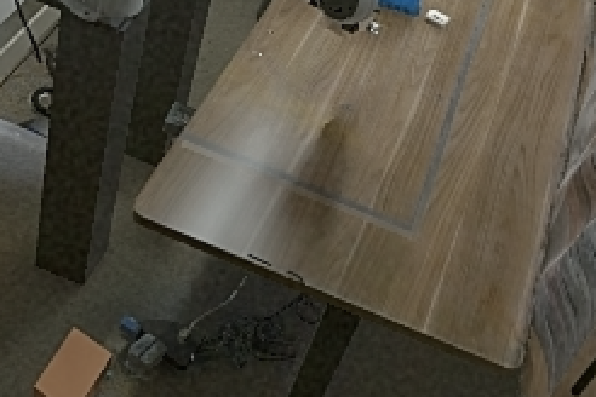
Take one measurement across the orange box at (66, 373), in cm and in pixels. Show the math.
True span ≈ 12.6 cm
Edge pixels: (50, 363), (94, 392)
Span in pixels = √((94 − 50)² + (392 − 363)²) = 53 px
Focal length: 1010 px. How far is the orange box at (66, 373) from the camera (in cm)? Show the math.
Depth = focal length × true span ÷ span in pixels = 1010 × 12.6 ÷ 53 = 240.1 cm
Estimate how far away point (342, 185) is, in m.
1.96
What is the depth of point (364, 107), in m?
2.14
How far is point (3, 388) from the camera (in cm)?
241.0
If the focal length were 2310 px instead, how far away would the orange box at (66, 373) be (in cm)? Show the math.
Depth = focal length × true span ÷ span in pixels = 2310 × 12.6 ÷ 53 = 549.2 cm
